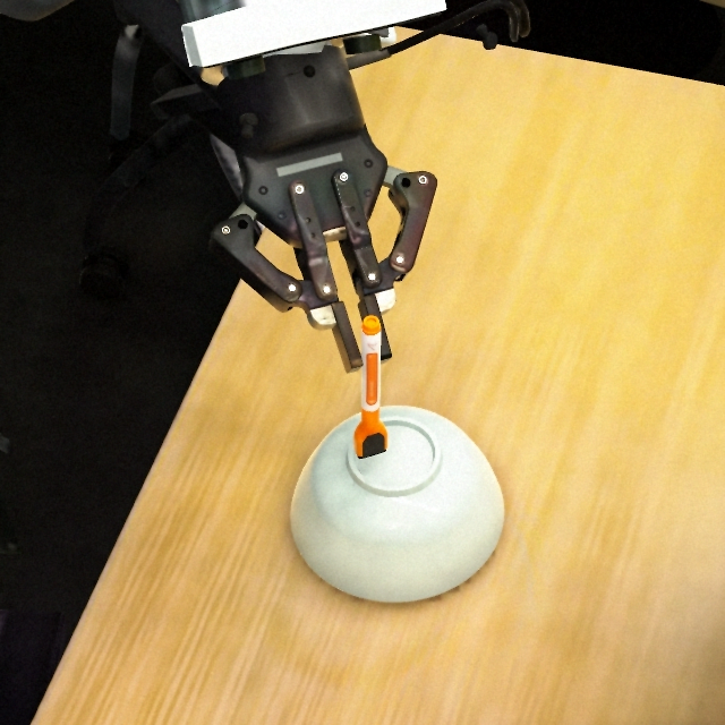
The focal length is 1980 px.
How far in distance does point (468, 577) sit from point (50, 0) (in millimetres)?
412

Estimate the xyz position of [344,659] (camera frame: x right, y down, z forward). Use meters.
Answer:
(-0.010, 0.173, 1.150)

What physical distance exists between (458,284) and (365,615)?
263 millimetres

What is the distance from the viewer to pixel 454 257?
1.34 meters

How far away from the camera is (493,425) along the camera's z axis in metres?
1.25

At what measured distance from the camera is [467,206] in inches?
53.94

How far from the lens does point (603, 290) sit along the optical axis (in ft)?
4.32

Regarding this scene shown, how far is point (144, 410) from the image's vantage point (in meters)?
2.20

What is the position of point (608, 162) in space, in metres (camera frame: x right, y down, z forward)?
(0.173, -0.140, 1.390)

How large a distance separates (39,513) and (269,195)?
1114mm

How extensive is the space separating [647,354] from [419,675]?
0.28m

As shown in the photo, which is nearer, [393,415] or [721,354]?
[393,415]

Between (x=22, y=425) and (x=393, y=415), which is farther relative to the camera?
(x=22, y=425)

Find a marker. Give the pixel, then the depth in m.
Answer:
[367,327], 1.044 m

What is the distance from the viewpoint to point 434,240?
135.2 cm

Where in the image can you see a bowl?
(375, 521)

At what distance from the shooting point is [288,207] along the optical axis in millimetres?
1080

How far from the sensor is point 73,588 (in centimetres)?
206.2

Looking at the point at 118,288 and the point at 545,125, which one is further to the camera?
the point at 118,288
